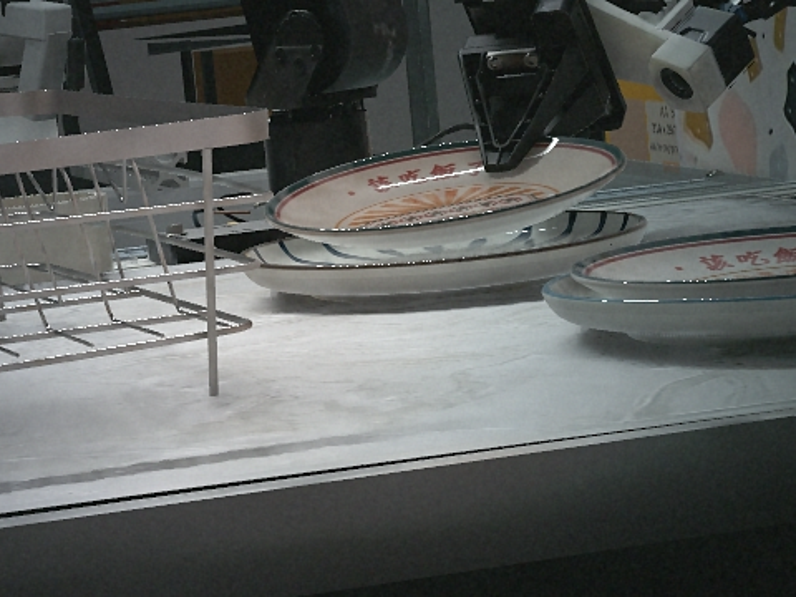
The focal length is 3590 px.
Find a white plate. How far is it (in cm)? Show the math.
Pixel: (368, 216)
Opposite edges: (267, 221), (625, 166)
Span in the image = √((625 − 267)² + (221 − 166)²) = 362 px
True span ≈ 17.7 cm
Distance = focal length × true span ÷ span in the image = 3590 × 17.7 ÷ 362 = 175.5 cm
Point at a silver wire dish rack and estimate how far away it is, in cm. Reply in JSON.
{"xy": [121, 145], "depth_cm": 141.6}
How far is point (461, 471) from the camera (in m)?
1.272
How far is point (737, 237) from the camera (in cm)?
160.4
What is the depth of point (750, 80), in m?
2.263
